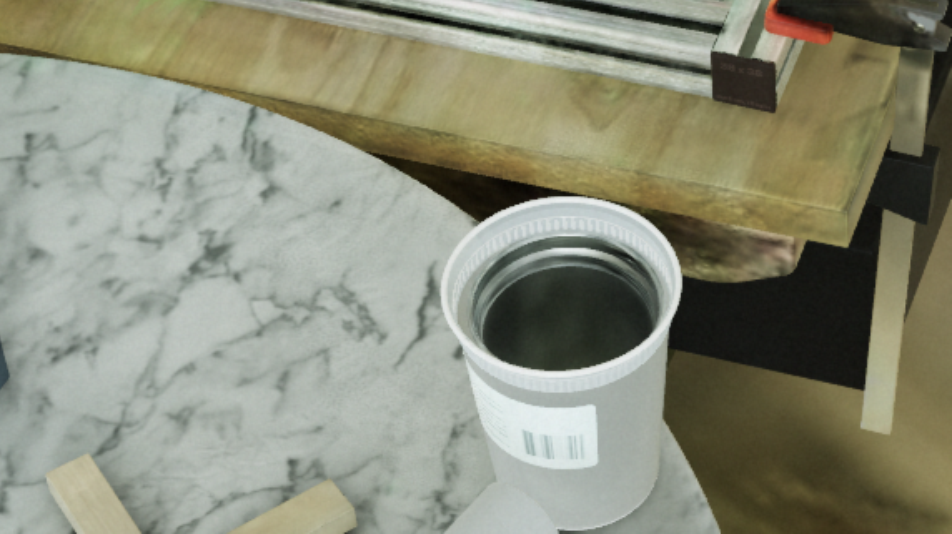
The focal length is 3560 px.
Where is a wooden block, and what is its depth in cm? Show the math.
Pixel: (84, 496)
Edge pixels: (68, 520), (113, 490)
Size in pixels = √((113 − 68)² + (520 − 490)²) = 54 px
Actual size ≈ 2.7 cm
Distance = focal length × actual size / size in pixels = 3560 × 2.7 / 54 = 178.0 cm
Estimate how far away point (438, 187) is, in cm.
208.9
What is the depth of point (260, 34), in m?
2.112
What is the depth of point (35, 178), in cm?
200.2
